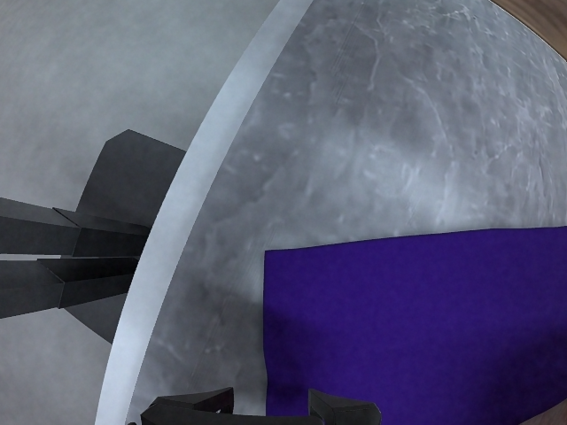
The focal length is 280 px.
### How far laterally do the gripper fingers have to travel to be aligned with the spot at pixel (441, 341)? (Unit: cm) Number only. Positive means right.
+12.7

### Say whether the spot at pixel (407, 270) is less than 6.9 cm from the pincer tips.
nope

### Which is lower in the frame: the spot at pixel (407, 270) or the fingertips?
the fingertips

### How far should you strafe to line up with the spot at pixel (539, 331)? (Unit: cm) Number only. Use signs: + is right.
+25.1

